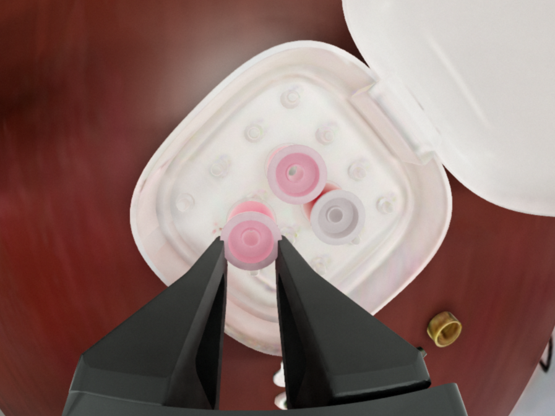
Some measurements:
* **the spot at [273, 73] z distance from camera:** 12.1 cm
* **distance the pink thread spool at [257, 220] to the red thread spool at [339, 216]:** 3.8 cm
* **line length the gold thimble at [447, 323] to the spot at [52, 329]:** 25.9 cm
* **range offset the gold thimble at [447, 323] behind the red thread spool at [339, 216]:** 3.3 cm
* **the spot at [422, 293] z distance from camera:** 16.4 cm
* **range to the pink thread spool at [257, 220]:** 10.5 cm
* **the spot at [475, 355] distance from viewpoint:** 18.6 cm
